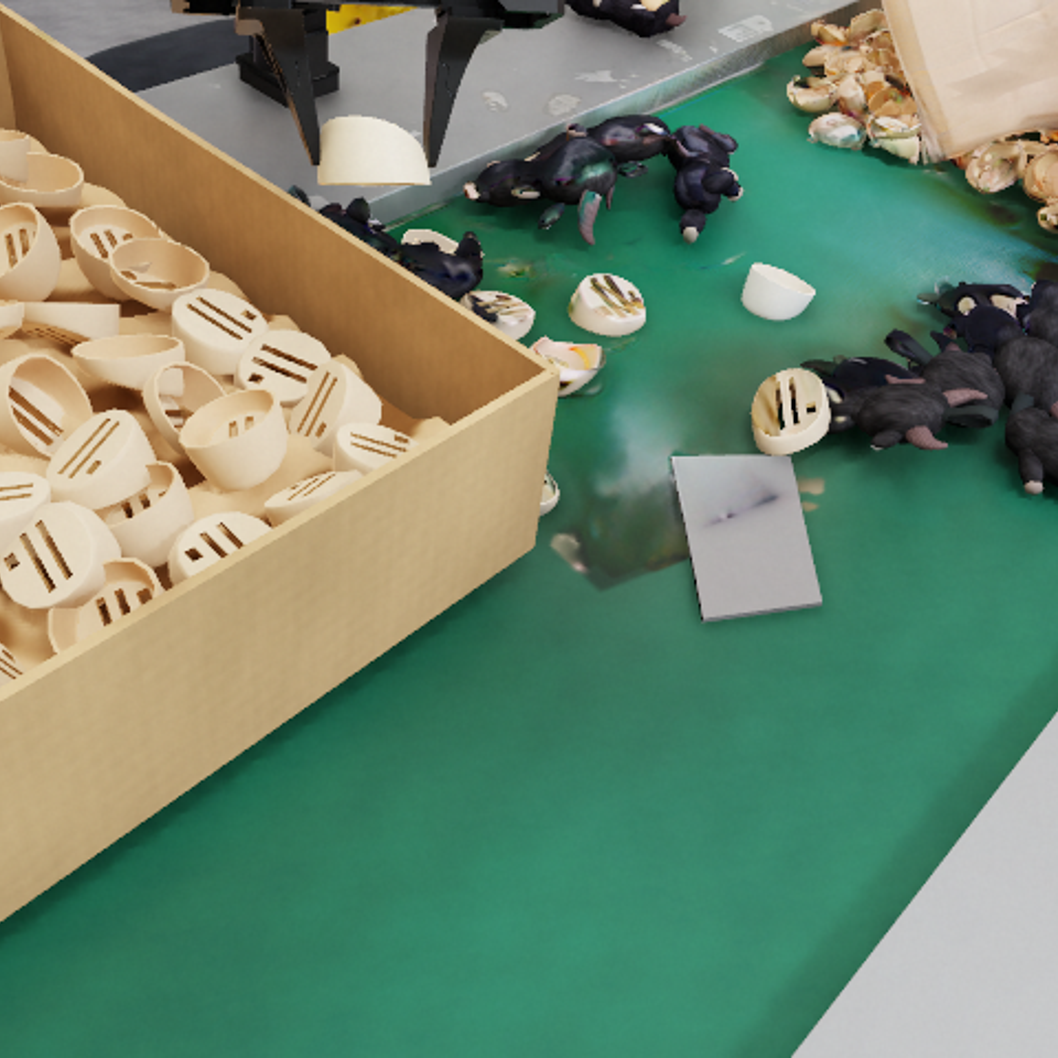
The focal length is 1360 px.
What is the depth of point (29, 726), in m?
0.548
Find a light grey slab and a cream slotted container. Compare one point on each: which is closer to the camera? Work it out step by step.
Light grey slab: pixel (735, 576), depth ≈ 87.2 cm
Cream slotted container: pixel (342, 148), depth ≈ 66.5 cm
Comparison: 66.5 < 87.2
Answer: cream slotted container
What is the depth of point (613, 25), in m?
1.401
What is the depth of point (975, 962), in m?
0.671
